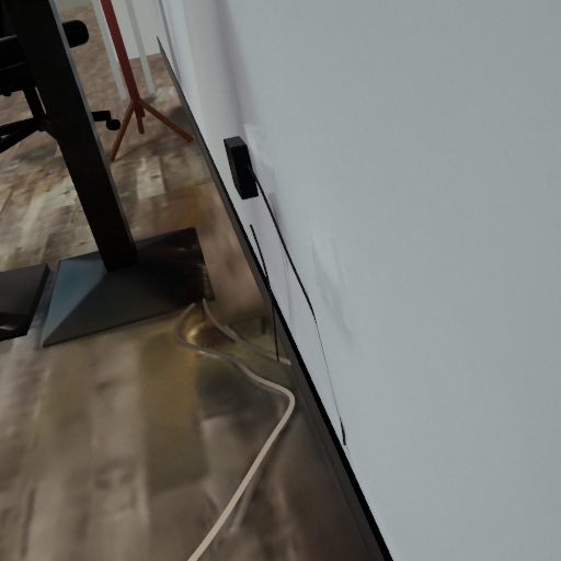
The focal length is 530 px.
camera depth of the red coat stand at pixel (138, 104)	86.5 inches.
camera-nearest of the point at (70, 132) and the black power adapter at pixel (236, 163)	The black power adapter at pixel (236, 163).
greater camera distance (the point at (60, 83), the point at (38, 104))	The point at (38, 104).
the point at (69, 72)-the point at (31, 92) closer to camera	The point at (69, 72).
the point at (112, 125) depth estimate	101.5 inches.
the point at (83, 198) z distance from camera	46.8 inches.
real distance the point at (38, 104) to the black power adapter at pixel (236, 163)	84.2 inches.
